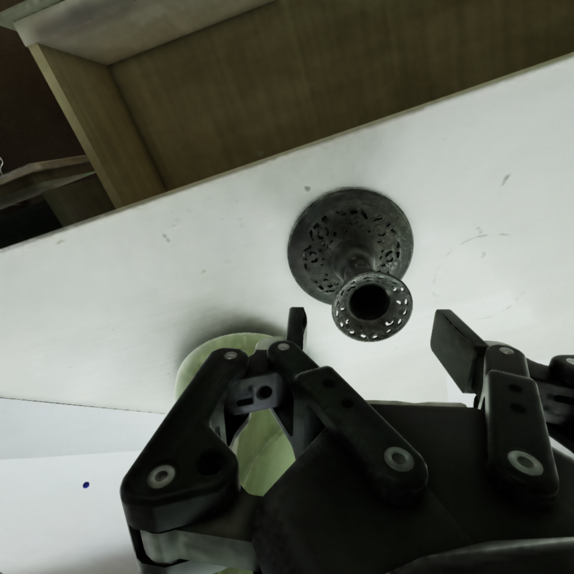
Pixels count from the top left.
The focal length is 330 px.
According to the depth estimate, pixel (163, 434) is 3.1 inches from the camera.
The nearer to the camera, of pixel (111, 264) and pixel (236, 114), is pixel (111, 264).
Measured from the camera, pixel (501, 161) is 8.7 inches away.
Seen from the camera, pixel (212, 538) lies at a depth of 2.6 inches.
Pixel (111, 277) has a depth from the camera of 10.6 inches.
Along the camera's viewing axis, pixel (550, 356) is 11.3 inches out.
